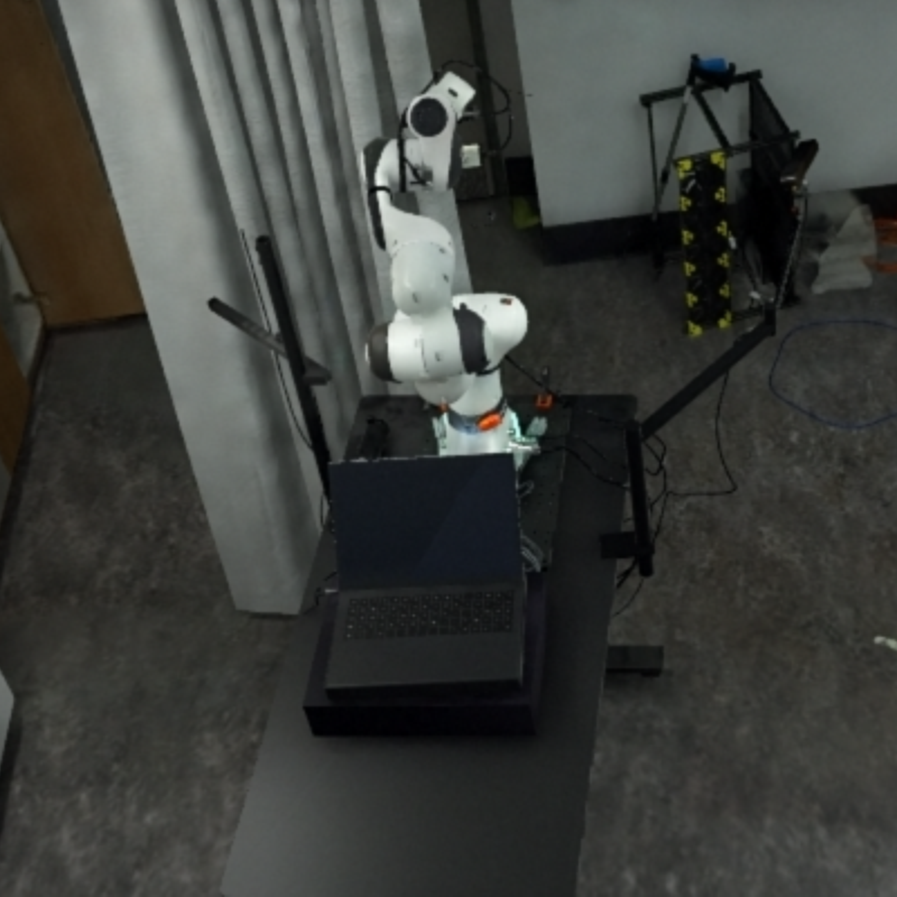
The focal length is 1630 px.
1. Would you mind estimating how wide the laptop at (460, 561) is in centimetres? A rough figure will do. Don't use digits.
Thirty-four centimetres.
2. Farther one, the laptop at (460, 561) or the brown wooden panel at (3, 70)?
The brown wooden panel.
